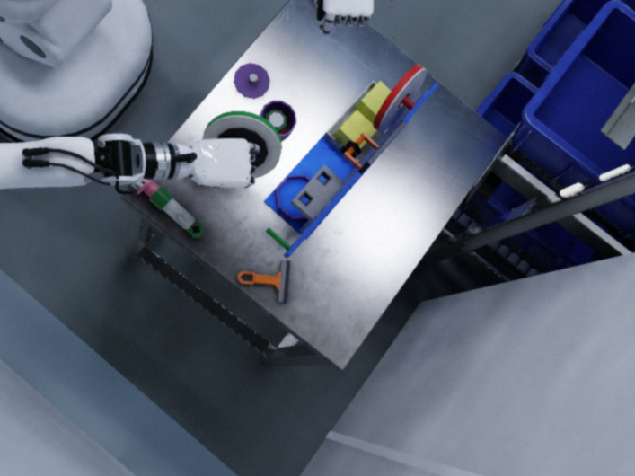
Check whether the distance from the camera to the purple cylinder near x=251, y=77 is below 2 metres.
yes
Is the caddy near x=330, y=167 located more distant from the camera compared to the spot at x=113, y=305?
no
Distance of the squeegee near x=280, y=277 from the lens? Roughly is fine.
1.5 metres
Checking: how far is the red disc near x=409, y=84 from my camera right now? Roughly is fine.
1.4 metres
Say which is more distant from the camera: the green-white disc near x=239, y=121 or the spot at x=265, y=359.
the spot at x=265, y=359
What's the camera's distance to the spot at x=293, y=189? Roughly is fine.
1.5 metres
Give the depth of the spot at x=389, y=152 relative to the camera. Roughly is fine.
1.6 metres
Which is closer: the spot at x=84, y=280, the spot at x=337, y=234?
the spot at x=337, y=234
